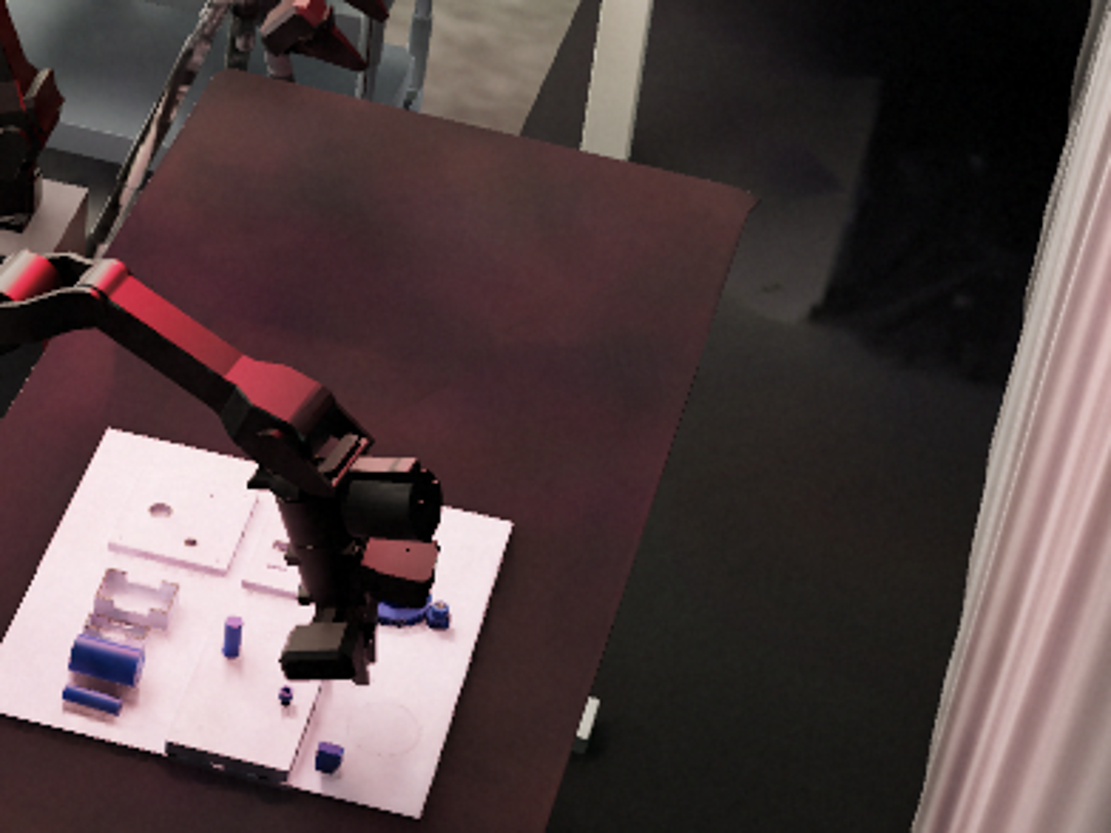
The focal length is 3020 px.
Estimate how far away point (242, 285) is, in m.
3.000
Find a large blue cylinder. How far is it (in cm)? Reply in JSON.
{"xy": [100, 655], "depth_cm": 252.6}
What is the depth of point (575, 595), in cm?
267.6
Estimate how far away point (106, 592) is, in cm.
262.8
